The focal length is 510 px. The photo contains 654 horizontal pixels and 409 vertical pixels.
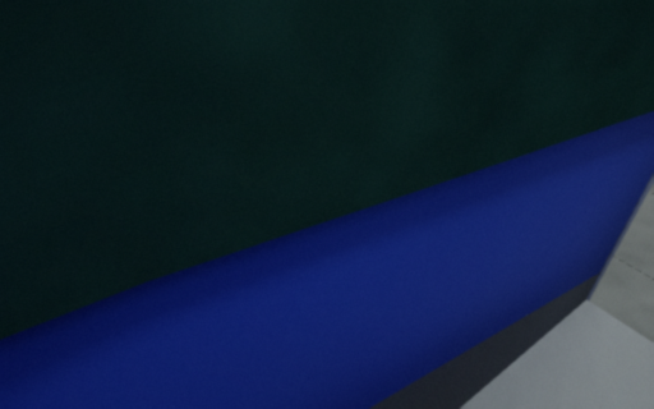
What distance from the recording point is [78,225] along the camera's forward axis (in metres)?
0.215

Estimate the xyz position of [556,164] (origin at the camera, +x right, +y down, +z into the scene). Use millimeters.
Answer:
(204, -36, 459)

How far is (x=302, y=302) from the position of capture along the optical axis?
351 millimetres

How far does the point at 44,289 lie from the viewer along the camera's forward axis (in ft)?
0.724

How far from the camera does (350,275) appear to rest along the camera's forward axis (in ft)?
1.205

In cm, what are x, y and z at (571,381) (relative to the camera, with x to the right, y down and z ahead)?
(24.9, 18.0, 52.3)

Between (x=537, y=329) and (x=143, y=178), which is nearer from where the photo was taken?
(x=143, y=178)

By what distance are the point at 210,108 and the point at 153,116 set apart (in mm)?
24

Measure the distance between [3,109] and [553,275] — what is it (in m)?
0.590

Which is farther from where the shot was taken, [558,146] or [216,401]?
[558,146]

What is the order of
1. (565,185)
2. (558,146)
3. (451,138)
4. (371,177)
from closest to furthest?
(371,177)
(451,138)
(558,146)
(565,185)

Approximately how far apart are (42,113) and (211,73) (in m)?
0.065

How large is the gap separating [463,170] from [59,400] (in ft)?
0.924

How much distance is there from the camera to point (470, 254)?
1.504 ft

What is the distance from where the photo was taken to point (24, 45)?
0.556 ft

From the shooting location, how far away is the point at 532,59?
33.4 cm

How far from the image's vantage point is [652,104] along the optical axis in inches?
18.82

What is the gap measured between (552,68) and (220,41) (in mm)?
247

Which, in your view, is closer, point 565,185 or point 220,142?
point 220,142

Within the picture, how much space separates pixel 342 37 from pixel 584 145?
324 millimetres

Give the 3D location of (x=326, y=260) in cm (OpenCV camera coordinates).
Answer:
(0.0, 3.7, 34.1)

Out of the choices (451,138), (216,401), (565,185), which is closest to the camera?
(451,138)

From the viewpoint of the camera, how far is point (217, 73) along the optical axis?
215 millimetres
